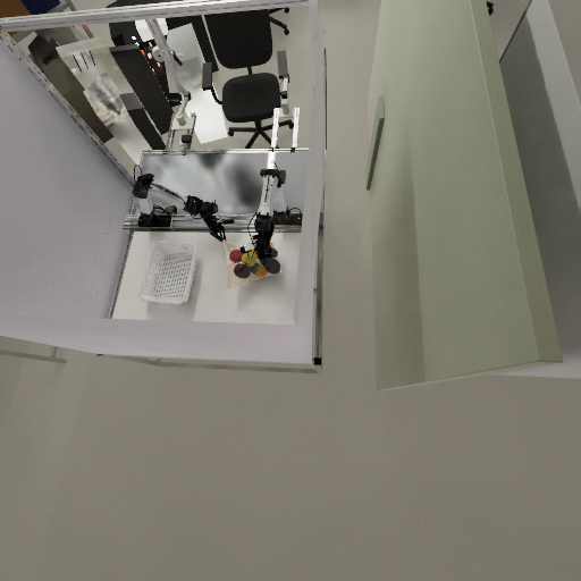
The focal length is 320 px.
<question>The white plastic basket at pixel (x=149, y=297) — depth? Use m. Just the number.</question>
<answer>1.74</answer>
<question>What's the distance between pixel (x=220, y=42) and the white plastic basket at pixel (x=149, y=297)? Use m. Just the number.</question>
<answer>2.06</answer>
<question>distance camera pixel (x=285, y=296)
Use m. Just the number.</question>
<answer>1.72</answer>
<question>What's the distance to pixel (x=186, y=202) from the camera position? Use m. Just the number.</question>
<answer>1.62</answer>
<question>Depth reading at pixel (x=220, y=42)? Use m. Just the number.</question>
<answer>2.43</answer>
<question>Assess if pixel (x=182, y=5) is at a larger distance from the camera than pixel (x=55, y=348). Yes or no?</question>
<answer>No.</answer>
